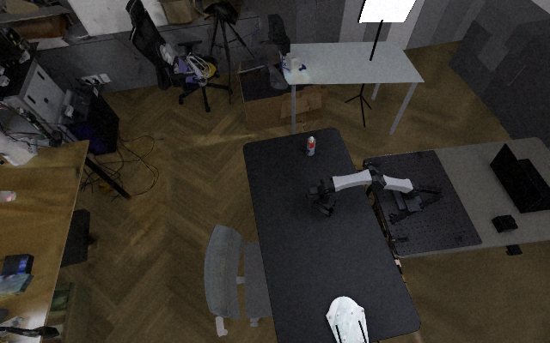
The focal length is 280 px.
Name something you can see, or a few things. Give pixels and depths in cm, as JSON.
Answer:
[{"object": "flat plate", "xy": [343, 318], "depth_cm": 133.5}, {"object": "push button box", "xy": [499, 224], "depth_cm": 152.3}, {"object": "laptop", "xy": [504, 166], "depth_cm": 163.4}]

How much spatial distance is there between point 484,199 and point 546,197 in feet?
1.118

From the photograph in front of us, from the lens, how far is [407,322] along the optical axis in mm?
1333

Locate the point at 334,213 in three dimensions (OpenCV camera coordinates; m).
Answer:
(0.351, 0.250, 1.644)

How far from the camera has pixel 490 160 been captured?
70.43 inches

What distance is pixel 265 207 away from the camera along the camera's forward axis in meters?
1.685

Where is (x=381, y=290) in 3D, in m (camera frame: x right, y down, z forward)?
(0.537, 0.602, 1.414)

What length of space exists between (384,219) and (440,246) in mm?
307

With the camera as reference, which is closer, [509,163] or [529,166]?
[509,163]

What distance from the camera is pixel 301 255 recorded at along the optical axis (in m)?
1.524

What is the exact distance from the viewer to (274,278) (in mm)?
1465

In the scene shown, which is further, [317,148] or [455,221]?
[317,148]

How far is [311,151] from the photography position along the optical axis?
1824mm

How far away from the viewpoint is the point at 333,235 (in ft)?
5.168

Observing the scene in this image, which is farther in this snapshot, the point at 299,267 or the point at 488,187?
the point at 488,187

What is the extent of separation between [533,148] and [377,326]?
5.148 feet

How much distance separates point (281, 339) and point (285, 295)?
0.630 ft

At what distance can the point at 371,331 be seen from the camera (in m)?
1.321
